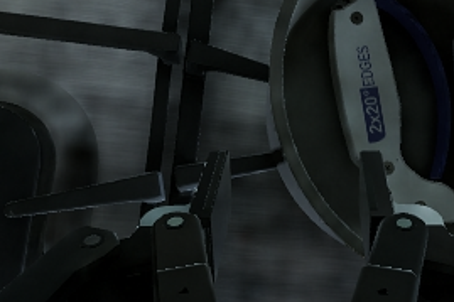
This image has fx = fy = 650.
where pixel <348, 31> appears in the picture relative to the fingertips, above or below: above
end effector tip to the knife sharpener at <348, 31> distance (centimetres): 16
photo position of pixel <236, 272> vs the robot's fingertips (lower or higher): lower
